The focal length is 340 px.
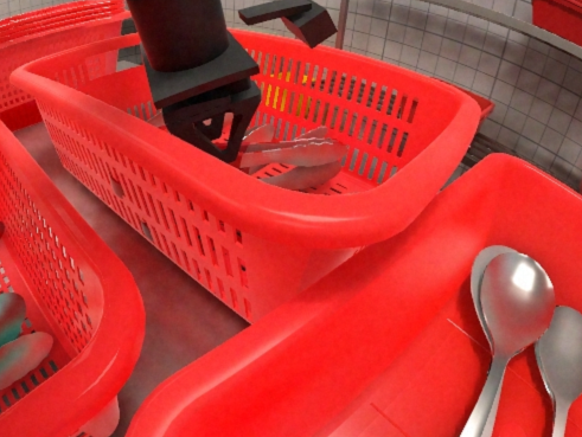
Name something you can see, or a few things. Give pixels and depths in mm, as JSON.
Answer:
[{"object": "steel serving spoon", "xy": [528, 296], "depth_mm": 273}, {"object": "nested red basket", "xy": [68, 17], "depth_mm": 404}]

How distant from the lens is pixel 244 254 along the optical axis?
0.180 metres

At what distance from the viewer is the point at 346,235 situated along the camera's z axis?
0.120m

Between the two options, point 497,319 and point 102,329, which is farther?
point 497,319

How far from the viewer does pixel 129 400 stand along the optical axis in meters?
0.190

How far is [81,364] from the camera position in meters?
0.090

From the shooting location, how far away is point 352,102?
38.6 cm

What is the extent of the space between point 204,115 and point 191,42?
1.97 inches

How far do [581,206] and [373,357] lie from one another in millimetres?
258

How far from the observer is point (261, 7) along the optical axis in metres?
0.210

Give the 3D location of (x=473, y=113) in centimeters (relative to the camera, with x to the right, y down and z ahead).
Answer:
(15.6, -9.0, 25.6)

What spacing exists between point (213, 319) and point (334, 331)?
13.6cm

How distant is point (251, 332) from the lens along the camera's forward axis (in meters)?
0.126

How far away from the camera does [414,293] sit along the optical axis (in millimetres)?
206

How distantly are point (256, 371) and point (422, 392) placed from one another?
6.42 inches

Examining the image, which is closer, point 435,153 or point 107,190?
point 435,153

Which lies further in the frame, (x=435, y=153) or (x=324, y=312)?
(x=435, y=153)

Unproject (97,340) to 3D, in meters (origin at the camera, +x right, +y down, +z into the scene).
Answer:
(-0.065, 0.041, 0.098)
